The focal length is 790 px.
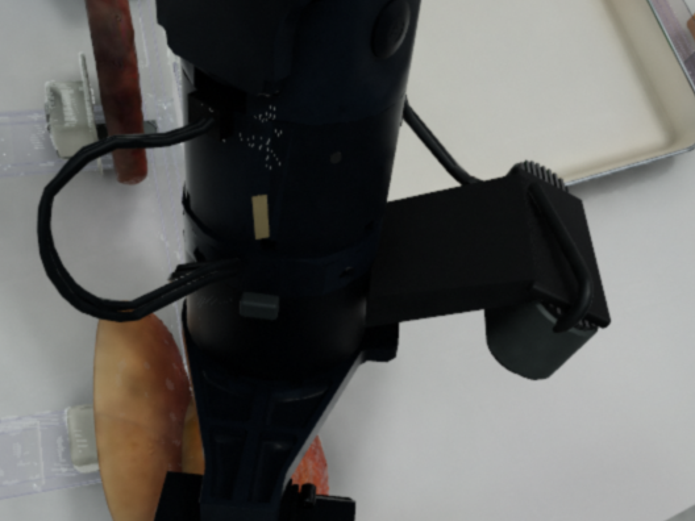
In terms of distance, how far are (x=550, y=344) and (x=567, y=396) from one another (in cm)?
20.2

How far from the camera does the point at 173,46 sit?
0.602 ft

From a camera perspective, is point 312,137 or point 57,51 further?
point 57,51

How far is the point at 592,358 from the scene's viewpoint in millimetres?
419

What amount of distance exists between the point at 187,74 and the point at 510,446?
0.271 m

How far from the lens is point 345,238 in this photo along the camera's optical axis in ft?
0.688

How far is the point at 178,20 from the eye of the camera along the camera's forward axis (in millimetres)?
178

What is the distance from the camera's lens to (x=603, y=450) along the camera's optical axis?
402mm

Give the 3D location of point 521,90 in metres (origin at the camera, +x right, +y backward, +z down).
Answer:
(0.103, -0.465, -0.100)

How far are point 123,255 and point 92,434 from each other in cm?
9.7

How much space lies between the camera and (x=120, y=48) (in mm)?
314

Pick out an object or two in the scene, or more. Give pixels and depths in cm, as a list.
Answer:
- brown meat patty (115, 74): 31.1 cm

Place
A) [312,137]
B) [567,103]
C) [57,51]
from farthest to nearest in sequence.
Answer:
[567,103], [57,51], [312,137]

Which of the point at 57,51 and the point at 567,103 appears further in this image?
the point at 567,103

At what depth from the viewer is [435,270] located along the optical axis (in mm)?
224

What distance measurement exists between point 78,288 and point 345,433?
22.3 centimetres

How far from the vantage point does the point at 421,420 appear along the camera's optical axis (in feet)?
1.271

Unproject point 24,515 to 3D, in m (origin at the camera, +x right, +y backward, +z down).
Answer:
(-0.136, -0.337, 0.108)
